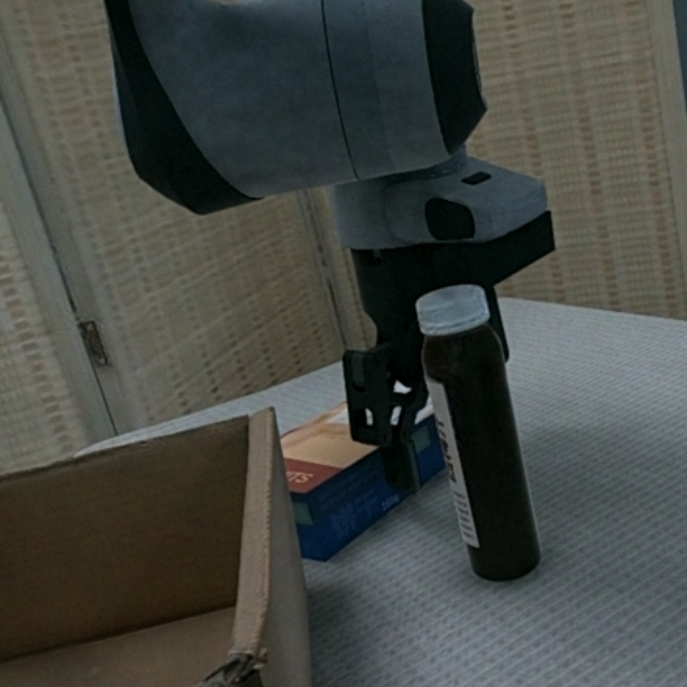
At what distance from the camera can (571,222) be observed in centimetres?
118.2

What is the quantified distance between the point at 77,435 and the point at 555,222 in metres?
0.63

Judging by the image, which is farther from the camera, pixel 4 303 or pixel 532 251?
pixel 4 303

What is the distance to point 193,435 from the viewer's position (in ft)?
1.75

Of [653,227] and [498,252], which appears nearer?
[498,252]

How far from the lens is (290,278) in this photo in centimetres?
126.4

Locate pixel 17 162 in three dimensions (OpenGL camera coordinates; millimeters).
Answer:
(-312, 173, -932)

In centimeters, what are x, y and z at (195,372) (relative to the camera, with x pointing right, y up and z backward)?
(-17.2, -3.5, -111.3)

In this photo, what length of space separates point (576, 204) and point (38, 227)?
2.082ft

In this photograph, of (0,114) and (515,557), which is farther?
(0,114)

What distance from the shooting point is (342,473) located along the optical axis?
59.6 centimetres

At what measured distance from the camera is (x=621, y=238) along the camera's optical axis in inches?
45.88

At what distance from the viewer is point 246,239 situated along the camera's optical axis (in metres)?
1.20

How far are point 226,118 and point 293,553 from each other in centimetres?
22.2

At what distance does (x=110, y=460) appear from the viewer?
0.54 meters

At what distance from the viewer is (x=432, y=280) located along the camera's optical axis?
56.4cm

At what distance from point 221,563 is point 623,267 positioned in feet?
2.59

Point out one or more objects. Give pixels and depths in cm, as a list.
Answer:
- dark bottle (455, 367): 47.7 cm
